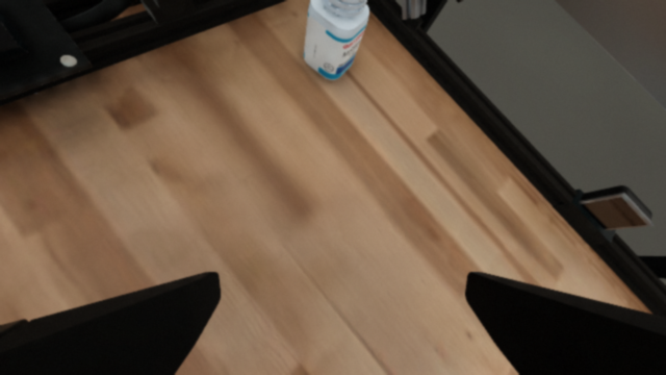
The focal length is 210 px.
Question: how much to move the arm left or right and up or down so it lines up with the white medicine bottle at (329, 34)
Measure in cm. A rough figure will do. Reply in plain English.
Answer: Jog 1 centimetre left and 14 centimetres up.

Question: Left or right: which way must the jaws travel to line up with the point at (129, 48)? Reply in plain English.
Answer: Left for the point at (129, 48).

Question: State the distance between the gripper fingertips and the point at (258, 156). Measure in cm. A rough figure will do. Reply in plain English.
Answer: Estimated at 16 centimetres.

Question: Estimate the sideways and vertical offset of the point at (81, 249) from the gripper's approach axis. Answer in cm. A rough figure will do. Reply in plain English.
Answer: Aligning the claw with the point at (81, 249) in the gripper's own frame takes 18 centimetres left and 3 centimetres down.

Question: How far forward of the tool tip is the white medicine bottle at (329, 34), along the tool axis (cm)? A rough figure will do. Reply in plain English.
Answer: Close to 15 centimetres.

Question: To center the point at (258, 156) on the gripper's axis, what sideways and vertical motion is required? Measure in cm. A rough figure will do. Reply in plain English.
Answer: The gripper should go 7 centimetres left and 3 centimetres up.

